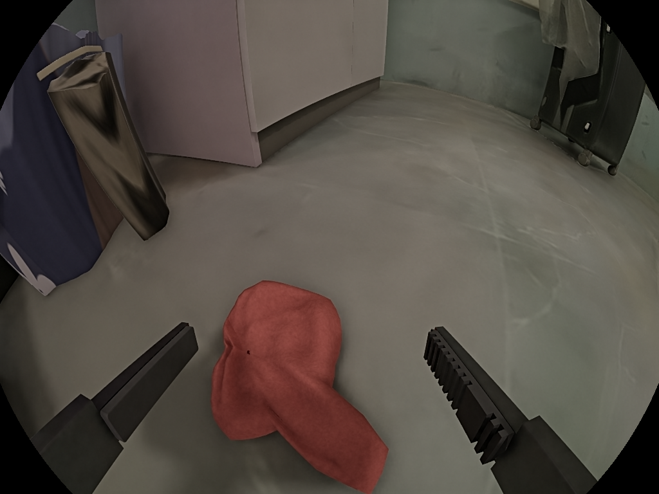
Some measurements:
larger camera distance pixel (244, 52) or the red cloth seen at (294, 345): pixel (244, 52)
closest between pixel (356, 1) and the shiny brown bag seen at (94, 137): the shiny brown bag seen at (94, 137)
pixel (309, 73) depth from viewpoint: 41.6 centimetres
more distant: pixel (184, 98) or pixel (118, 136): pixel (184, 98)
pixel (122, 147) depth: 20.8 centimetres
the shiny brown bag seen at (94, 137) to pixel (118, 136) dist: 3.4 centimetres
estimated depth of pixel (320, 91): 48.3 centimetres
